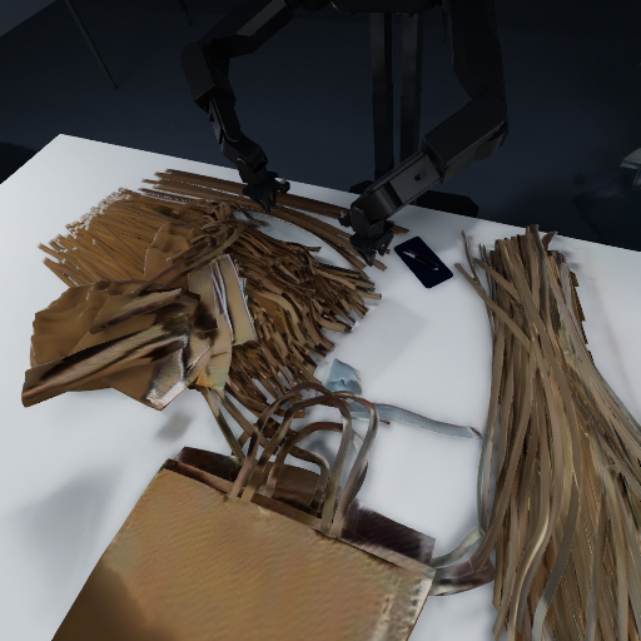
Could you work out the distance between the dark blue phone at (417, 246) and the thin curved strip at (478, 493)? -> 640 millimeters
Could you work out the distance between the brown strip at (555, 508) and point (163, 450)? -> 791 millimeters
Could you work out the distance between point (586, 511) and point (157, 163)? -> 1618 millimeters
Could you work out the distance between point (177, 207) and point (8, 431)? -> 752 millimeters
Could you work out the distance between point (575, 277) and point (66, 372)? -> 1200 millimeters
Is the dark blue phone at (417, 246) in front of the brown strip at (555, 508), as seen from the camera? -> no
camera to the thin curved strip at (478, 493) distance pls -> 832 millimeters
